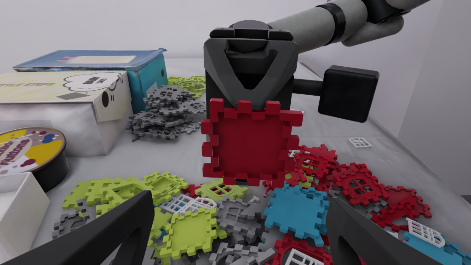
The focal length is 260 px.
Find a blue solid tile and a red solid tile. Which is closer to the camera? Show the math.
Blue solid tile: pixel (306, 217), depth ≈ 25.0 cm
Red solid tile: pixel (268, 133), depth ≈ 14.3 cm
Depths: 14.3 < 25.0
Answer: red solid tile
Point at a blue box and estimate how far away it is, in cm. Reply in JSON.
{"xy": [146, 70], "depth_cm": 57.0}
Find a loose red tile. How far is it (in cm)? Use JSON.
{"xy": [382, 218], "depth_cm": 30.2}
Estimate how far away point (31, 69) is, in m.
0.516
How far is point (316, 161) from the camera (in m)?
0.388
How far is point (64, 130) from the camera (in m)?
0.396
